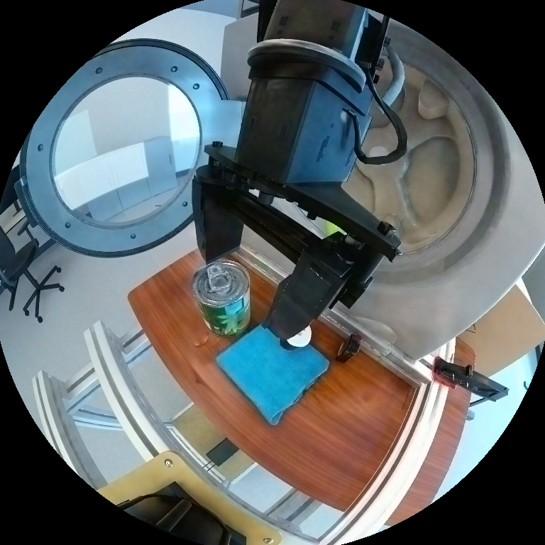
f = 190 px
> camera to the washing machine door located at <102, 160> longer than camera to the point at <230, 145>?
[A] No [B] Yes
A
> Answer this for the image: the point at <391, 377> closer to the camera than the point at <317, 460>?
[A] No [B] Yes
A
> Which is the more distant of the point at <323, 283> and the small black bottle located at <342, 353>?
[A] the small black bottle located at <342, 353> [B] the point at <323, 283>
A
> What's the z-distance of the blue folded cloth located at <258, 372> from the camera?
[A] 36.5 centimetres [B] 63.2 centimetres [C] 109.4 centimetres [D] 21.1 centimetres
D
